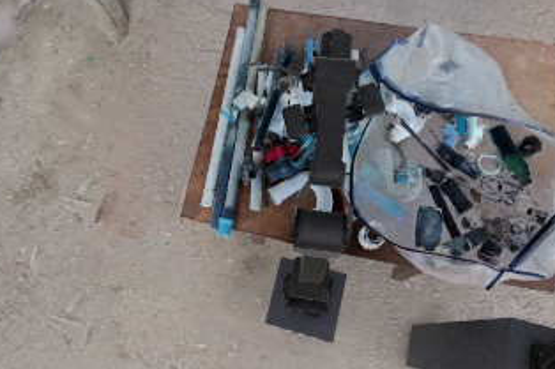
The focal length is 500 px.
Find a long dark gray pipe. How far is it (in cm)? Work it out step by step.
Location: (230, 131)
Opposite edges: (214, 229), (233, 122)
Apparent size = sqrt((233 - 214)^2 + (229 - 122)^2) = 109 px
Real size: about 25.4 cm
Depth = focal length * real size / apparent size = 500 * 25.4 / 109 = 116.5 cm
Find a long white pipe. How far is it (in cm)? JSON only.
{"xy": [220, 138], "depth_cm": 114.5}
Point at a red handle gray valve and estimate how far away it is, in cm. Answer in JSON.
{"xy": [281, 172], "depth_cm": 108.6}
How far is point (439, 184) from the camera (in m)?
1.05
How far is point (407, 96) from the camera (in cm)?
95.1
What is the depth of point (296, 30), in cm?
123.5
